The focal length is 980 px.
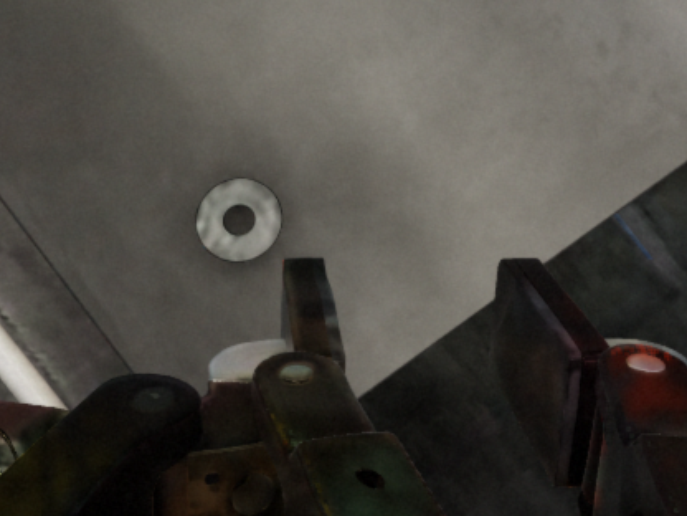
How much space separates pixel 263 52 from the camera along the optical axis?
231 mm

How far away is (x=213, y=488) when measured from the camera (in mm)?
122

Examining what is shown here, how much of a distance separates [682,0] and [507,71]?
44mm

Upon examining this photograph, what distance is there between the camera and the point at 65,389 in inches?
42.23

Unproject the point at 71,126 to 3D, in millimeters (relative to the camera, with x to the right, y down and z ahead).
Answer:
(-65, -31, 229)

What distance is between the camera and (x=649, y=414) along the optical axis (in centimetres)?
11.9

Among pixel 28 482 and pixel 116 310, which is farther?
pixel 116 310

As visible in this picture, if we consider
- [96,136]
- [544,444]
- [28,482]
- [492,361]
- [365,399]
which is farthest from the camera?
[365,399]

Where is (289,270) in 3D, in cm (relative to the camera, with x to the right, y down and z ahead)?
(-0.9, 0.2, 16.2)

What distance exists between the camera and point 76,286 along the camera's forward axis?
23.2 cm

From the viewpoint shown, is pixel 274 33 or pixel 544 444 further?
pixel 274 33

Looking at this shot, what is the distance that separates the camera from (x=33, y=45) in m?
0.23

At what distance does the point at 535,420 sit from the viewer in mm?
154

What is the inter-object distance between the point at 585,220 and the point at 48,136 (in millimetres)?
129

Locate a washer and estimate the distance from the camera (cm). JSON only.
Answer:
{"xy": [232, 191], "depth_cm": 22.9}

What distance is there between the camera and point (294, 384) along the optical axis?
0.402ft

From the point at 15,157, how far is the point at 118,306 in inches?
1.69

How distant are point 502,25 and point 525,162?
0.03 m
